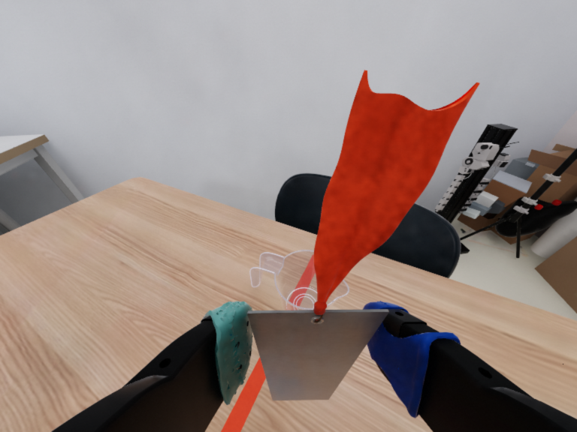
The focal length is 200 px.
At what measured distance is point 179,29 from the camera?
2.380 feet

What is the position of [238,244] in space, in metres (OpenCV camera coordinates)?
(-0.108, 0.062, 0.433)

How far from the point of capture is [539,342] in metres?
0.290

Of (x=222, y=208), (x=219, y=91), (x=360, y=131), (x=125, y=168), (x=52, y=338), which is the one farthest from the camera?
(x=125, y=168)

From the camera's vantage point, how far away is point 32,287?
1.168 feet

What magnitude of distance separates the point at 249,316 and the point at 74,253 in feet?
1.841

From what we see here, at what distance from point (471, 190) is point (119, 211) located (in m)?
1.624

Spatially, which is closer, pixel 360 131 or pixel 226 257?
pixel 360 131

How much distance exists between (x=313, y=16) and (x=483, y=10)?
0.725 meters

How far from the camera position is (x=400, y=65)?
912 millimetres

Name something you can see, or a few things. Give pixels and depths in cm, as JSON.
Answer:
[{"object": "orange tape", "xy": [237, 424], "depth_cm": 22.6}]

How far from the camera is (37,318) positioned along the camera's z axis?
12.42 inches

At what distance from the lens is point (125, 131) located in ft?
2.954

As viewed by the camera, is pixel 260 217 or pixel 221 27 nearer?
pixel 260 217

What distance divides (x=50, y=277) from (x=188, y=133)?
0.767 meters

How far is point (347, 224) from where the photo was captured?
4.6 cm

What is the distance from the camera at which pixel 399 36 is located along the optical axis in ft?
2.766

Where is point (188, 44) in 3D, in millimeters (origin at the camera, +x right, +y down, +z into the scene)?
(-374, -646, 754)
